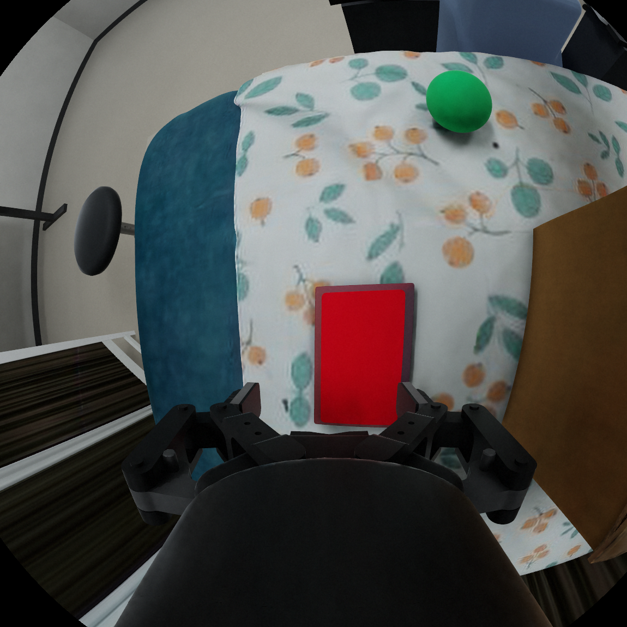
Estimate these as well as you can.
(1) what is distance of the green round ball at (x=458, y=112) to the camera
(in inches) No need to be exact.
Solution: 6 inches
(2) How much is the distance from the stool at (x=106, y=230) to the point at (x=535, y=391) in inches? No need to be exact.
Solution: 41 inches
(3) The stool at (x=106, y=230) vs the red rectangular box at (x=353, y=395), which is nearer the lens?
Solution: the red rectangular box
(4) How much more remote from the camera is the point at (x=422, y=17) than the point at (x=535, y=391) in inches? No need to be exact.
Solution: 2 inches
